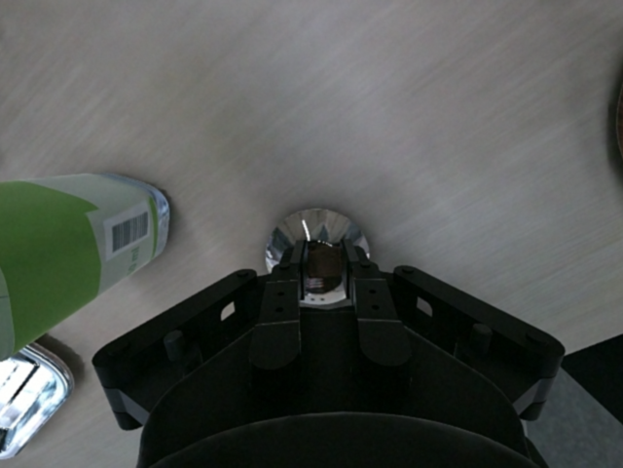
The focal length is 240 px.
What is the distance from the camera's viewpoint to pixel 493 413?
0.158ft

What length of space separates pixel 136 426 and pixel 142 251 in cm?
11.0

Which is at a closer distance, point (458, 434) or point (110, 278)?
point (458, 434)

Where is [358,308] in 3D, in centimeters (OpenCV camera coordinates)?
(1.5, 2.3, 7.4)

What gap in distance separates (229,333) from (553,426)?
1.97 m

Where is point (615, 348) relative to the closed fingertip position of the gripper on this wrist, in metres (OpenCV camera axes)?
(0.333, 0.113, 0.099)

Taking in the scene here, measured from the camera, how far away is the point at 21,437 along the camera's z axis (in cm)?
25.7

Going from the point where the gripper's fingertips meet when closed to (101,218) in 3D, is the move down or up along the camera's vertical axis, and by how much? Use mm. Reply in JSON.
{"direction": "up", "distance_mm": 22}

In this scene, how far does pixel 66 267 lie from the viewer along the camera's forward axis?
0.348 feet

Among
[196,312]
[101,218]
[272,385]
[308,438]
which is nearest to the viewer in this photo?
[308,438]

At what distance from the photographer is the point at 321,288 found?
0.17 meters

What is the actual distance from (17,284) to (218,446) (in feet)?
0.37

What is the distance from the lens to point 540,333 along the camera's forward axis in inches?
2.54

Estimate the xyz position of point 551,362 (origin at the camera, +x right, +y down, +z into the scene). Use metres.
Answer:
(0.063, 0.034, 0.060)

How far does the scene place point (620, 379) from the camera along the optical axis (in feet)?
0.78

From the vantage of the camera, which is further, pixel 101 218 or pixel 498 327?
pixel 101 218

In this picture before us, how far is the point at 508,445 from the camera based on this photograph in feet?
0.14

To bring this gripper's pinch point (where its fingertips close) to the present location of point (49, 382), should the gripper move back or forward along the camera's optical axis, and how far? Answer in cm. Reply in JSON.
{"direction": "forward", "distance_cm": 9.7}

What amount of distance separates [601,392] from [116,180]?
0.57m

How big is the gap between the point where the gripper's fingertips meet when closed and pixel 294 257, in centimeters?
3.1

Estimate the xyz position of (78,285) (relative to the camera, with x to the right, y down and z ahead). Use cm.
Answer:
(-10.6, 2.3, 11.5)

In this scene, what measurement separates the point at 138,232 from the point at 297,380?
0.452ft

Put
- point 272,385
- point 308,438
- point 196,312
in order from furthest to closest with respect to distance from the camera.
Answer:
point 196,312 → point 272,385 → point 308,438

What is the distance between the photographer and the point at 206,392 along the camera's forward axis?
0.06 meters

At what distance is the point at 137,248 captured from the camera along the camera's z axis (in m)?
0.15

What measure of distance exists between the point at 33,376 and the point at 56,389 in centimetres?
4.5
